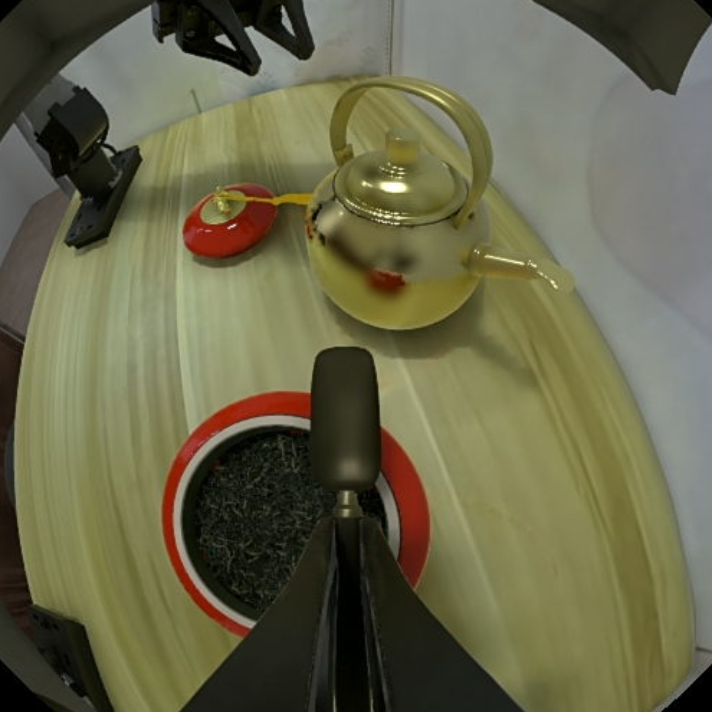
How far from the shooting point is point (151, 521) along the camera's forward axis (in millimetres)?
201

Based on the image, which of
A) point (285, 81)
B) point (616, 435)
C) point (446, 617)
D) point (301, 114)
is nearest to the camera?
point (446, 617)

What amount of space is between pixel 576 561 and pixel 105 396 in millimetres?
415

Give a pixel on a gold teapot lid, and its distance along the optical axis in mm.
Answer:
(380, 190), 163 mm

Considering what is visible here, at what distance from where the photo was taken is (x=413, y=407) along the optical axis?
230mm

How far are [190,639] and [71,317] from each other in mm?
346

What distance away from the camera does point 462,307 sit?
0.849 feet

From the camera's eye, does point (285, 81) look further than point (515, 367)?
Yes

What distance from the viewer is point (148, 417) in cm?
23.3

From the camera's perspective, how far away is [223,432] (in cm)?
12.9

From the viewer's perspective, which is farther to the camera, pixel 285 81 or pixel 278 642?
pixel 285 81

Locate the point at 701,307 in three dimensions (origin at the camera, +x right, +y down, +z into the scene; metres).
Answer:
(0.234, -0.029, 0.134)

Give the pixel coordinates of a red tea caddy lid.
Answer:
[240,213]

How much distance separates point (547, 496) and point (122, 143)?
791 millimetres

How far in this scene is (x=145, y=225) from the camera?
32.0 cm

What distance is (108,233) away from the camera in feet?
1.051

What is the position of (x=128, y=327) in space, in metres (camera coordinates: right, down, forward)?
(-0.220, -0.025, 0.267)

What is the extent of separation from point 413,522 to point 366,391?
0.059 m

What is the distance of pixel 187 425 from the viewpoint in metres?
0.231
